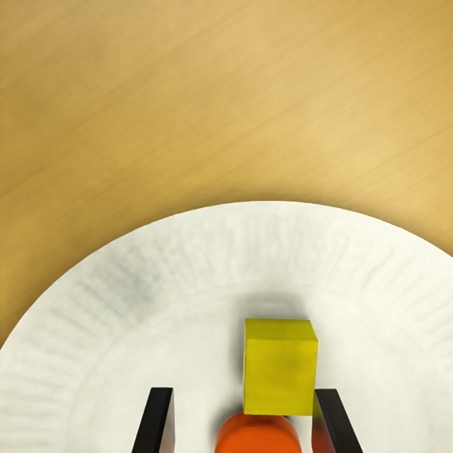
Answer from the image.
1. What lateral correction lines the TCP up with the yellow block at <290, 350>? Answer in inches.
right: 0.7 in
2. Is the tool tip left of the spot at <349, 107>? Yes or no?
yes
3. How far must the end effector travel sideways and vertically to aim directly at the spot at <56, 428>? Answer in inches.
left: 2.9 in, down: 1.2 in
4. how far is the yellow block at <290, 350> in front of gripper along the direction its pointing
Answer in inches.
~0.8 in
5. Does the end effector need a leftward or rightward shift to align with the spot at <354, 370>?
right
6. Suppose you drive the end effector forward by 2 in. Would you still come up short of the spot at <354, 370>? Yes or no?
no
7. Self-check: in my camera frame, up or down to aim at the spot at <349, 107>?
up
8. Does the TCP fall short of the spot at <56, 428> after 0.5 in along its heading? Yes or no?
yes
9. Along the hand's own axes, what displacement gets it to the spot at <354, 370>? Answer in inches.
right: 1.9 in, down: 0.4 in, forward: 1.5 in
